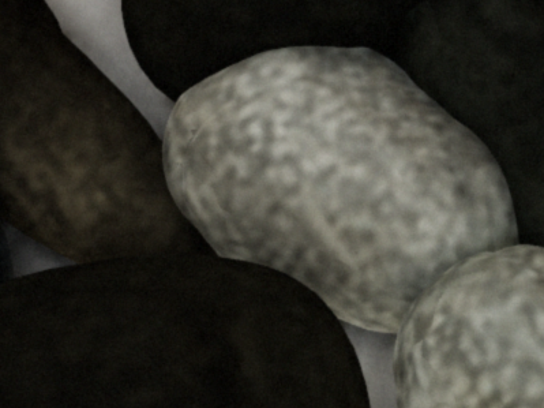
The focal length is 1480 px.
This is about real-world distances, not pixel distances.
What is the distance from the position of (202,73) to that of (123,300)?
0.236 ft

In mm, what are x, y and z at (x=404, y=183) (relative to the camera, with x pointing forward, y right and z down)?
(341, 31, -5)

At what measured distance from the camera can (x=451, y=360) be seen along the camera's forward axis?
12.70 inches

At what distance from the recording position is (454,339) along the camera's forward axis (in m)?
0.323

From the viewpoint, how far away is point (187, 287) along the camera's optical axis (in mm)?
327

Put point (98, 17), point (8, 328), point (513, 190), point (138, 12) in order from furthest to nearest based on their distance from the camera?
1. point (98, 17)
2. point (138, 12)
3. point (513, 190)
4. point (8, 328)

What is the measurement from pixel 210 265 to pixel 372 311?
44 millimetres

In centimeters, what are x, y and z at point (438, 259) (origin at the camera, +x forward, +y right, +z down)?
(34.1, 3.8, 1.3)

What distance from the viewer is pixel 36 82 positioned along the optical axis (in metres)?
0.361

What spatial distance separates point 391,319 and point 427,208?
0.032m

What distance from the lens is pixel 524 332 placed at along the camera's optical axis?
31.8cm

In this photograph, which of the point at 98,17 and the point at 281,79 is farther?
the point at 98,17

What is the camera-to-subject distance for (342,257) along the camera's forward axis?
34.7 centimetres

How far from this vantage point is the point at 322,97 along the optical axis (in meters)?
0.352

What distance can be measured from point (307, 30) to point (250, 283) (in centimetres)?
6.8

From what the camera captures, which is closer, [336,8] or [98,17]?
[336,8]

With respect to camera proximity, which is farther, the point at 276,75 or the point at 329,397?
the point at 276,75

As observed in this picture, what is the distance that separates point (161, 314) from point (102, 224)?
0.057m

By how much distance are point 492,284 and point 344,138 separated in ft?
0.166

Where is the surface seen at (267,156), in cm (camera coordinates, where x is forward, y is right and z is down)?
(34.9, -0.1, -1.1)

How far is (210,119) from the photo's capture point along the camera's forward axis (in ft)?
1.175

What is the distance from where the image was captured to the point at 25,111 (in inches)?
14.18

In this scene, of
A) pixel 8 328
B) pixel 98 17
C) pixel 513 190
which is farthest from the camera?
pixel 98 17
